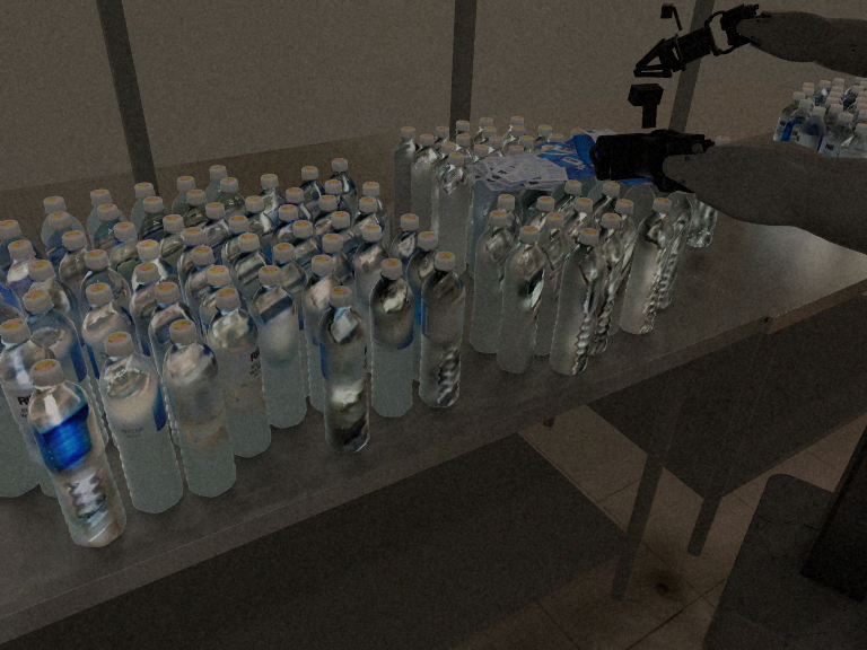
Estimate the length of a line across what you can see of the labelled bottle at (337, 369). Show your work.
Real size ≈ 6.1 cm
Endpoints: (320, 370), (367, 368)
Apparent size = √((367 − 320)² + (370 − 368)²) = 47 px
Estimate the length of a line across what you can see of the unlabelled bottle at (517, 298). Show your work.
Real size ≈ 6.1 cm
Endpoints: (502, 297), (541, 301)
Apparent size = √((541 − 502)² + (301 − 297)²) = 39 px
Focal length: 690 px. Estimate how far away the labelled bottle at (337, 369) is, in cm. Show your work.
Depth = focal length × real size / apparent size = 690 × 6.1 / 47 = 89.6 cm
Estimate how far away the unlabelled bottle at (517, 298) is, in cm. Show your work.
Depth = focal length × real size / apparent size = 690 × 6.1 / 39 = 107.9 cm
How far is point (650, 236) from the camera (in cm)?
113.1
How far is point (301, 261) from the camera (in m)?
1.007
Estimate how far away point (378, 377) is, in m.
0.986
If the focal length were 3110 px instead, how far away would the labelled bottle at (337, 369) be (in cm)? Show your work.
Depth = focal length × real size / apparent size = 3110 × 6.1 / 47 = 403.6 cm
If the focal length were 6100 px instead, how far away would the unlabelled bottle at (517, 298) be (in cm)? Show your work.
Depth = focal length × real size / apparent size = 6100 × 6.1 / 39 = 954.1 cm
